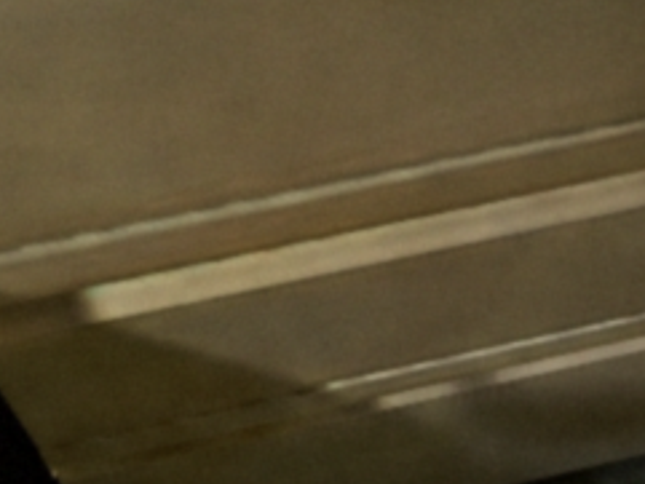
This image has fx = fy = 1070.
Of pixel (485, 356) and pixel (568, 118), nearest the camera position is pixel (568, 118).
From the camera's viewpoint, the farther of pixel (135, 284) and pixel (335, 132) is pixel (135, 284).
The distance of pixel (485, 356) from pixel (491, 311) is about 1.8 in.
